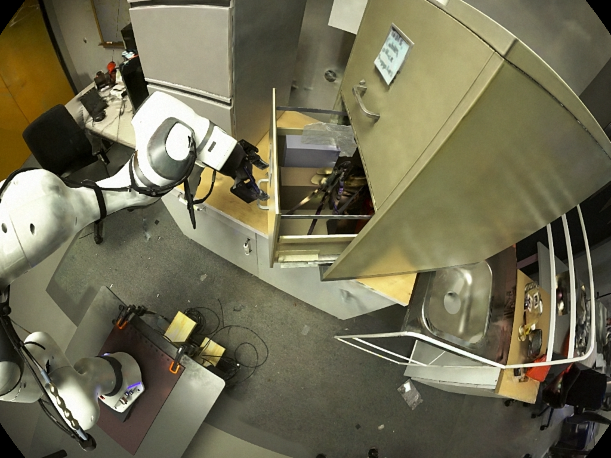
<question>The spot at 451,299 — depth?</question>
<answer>100.4 cm.</answer>
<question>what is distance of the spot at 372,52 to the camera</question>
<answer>37.0 cm.</answer>
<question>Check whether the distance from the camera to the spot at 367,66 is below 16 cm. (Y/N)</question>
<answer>N.</answer>
